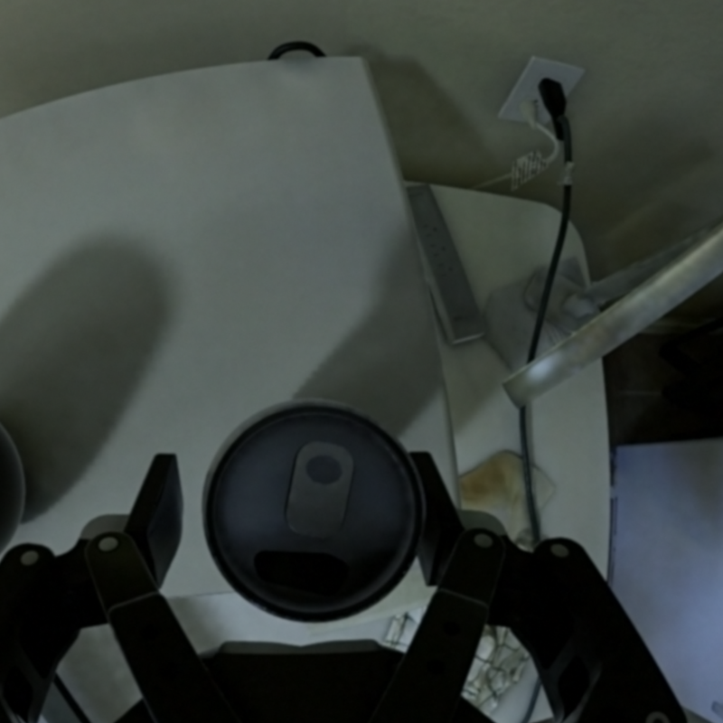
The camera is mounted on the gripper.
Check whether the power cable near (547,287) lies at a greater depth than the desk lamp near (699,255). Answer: yep
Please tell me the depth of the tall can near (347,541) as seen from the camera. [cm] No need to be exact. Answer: 11 cm
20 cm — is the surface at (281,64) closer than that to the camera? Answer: nope
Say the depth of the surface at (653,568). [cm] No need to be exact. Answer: 112 cm
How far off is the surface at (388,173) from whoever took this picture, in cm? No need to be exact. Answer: 29 cm
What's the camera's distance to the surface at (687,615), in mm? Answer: 951 mm
